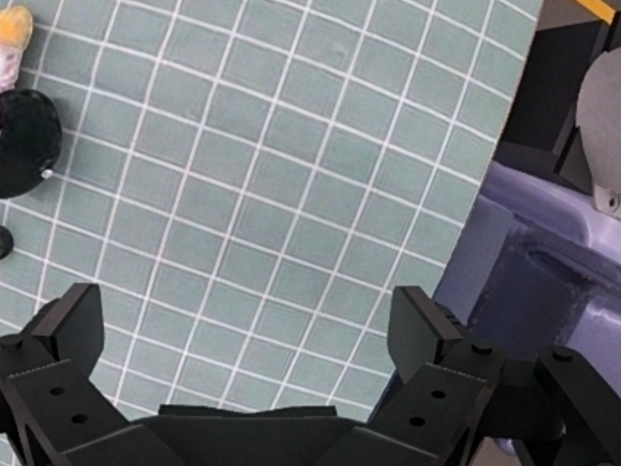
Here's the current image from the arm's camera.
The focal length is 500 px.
Prompt: how far apart the plush doll at (28, 142) and the spot at (491, 343)
[centimetres] A rough figure will do. Leave out the unit.
Response: 32

Prompt: From the camera's point of view, is the spot at (454, 115) or the plush doll at (28, 142) farther away?
Response: spot at (454, 115)

Prompt: dist the spot at (141, 396) to the spot at (466, 368) (centimetres)? A rough figure will do. Leave out the unit.
Response: 41

Prompt: Range to the spot at (466, 368) (centimetres)? A rough figure will do. Leave out the unit.
Response: 10

Prompt: Based on this photo, what's the distance between the spot at (614, 384) and the spot at (378, 418) (centimetres)? A rough figure will do. Leave out the unit.
Response: 52

Prompt: Which is nearer to the camera, would you say: the spot at (614, 384) or the spot at (378, 418)?
Response: spot at (378, 418)

Prompt: Tell me the distance from the viewpoint to the spot at (491, 343). [centimetres] A rough figure will do. Leave out the unit.
Response: 10

Prompt: In terms of distance to the camera, which is greater: the spot at (141, 396) or the spot at (588, 443)?
Response: spot at (141, 396)

